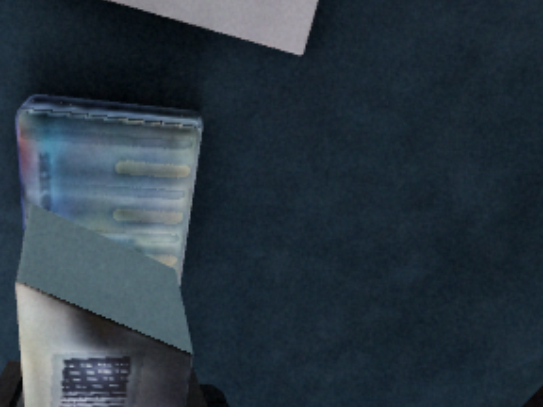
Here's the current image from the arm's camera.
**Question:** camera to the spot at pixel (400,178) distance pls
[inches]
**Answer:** 8.5 inches.

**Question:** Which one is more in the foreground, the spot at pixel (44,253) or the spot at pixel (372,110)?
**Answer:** The spot at pixel (44,253).

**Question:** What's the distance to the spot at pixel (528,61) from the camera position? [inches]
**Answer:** 8.1 inches.

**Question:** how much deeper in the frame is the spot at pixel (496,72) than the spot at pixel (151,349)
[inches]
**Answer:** 3.7 inches.

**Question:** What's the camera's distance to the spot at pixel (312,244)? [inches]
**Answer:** 8.8 inches.

